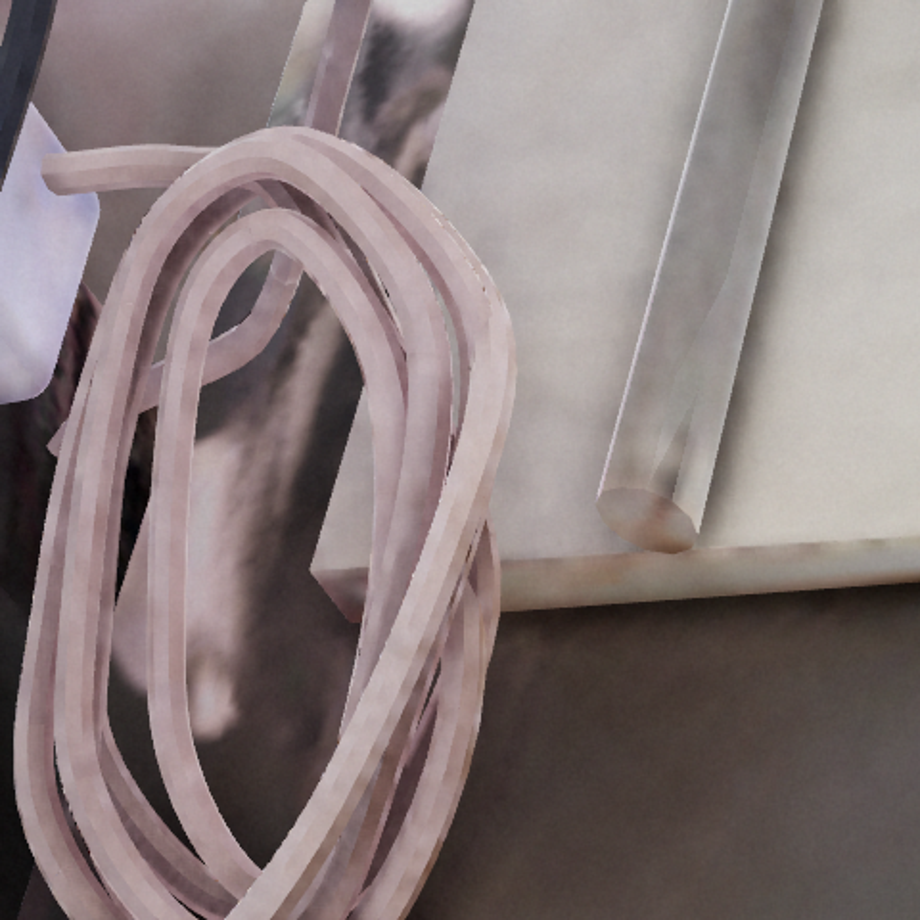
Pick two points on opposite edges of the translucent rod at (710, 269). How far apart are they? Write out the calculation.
True size ≈ 1.0 cm
Edges: (659, 258), (756, 280)
Size in the image = √((756 - 659)² + (280 - 258)²) = 99 px
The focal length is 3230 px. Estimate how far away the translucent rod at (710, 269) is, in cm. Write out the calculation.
Depth = focal length · true size / size in the image = 3230 · 1.0 / 99 = 32.6 cm
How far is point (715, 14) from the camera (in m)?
0.356
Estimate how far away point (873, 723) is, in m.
0.296
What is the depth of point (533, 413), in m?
0.328
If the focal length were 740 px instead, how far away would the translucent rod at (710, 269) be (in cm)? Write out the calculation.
Depth = focal length · true size / size in the image = 740 · 1.0 / 99 = 7.5 cm
